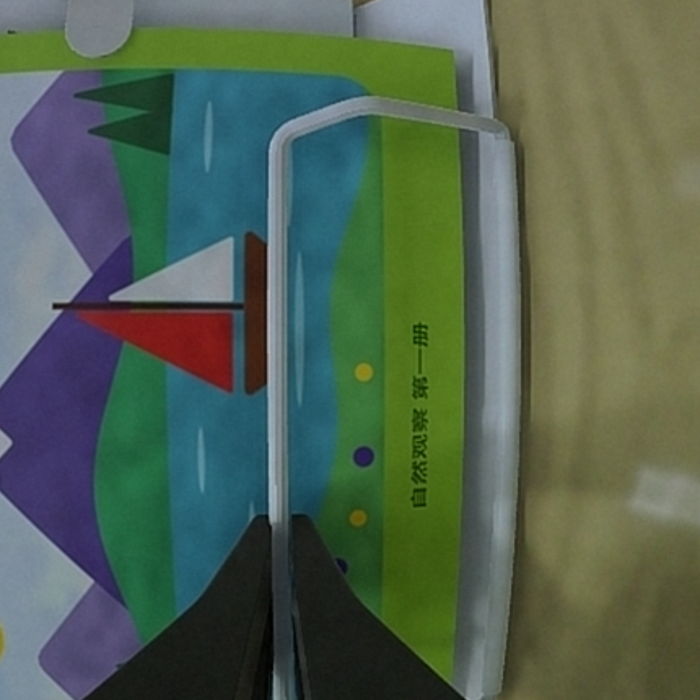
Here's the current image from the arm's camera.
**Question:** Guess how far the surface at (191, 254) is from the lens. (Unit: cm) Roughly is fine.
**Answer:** roughly 11 centimeters

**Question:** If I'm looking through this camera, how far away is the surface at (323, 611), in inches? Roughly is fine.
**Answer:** roughly 3 inches

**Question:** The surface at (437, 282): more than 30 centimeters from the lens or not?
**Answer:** no

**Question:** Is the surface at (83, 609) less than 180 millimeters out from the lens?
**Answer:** yes

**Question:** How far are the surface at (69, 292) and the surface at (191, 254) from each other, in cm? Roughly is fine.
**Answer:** roughly 2 centimeters

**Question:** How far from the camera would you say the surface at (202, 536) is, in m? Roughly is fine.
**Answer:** roughly 0.11 meters

